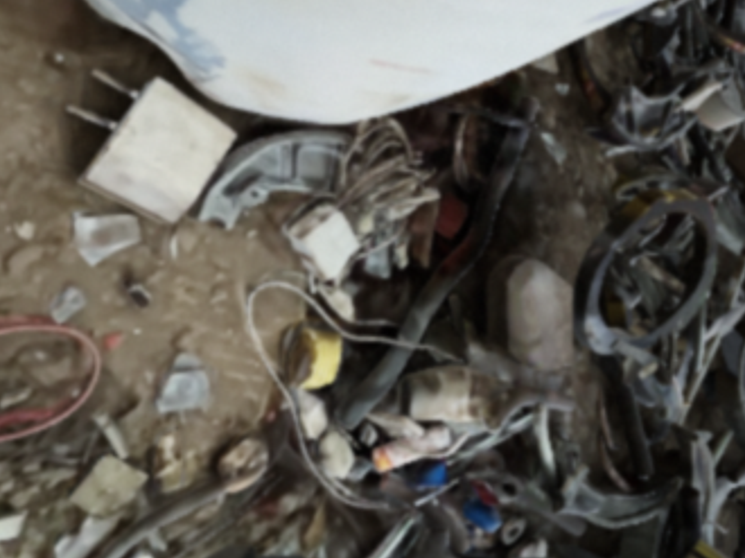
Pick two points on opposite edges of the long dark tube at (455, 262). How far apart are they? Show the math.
Physical span ≈ 17.5 cm
Edge pixels: (413, 342), (528, 129)
Span in the image = √((528 − 413)² + (342 − 129)²) = 242 px
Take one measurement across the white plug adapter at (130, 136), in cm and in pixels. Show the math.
Physical span ≈ 6.6 cm
Edge pixels: (89, 110), (205, 185)
Span in the image = √((205 − 89)² + (185 − 110)²) = 138 px
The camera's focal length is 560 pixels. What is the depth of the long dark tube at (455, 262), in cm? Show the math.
Distance = focal length × physical span ÷ span in the image = 560 × 17.5 ÷ 242 = 40.5 cm
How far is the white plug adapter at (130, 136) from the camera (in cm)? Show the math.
Distance = focal length × physical span ÷ span in the image = 560 × 6.6 ÷ 138 = 26.8 cm
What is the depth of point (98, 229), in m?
0.285
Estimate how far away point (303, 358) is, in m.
0.352
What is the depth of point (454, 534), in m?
0.391
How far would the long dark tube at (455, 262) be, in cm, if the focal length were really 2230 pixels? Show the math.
Distance = focal length × physical span ÷ span in the image = 2230 × 17.5 ÷ 242 = 161.3 cm
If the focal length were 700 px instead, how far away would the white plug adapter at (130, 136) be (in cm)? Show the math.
Distance = focal length × physical span ÷ span in the image = 700 × 6.6 ÷ 138 = 33.5 cm
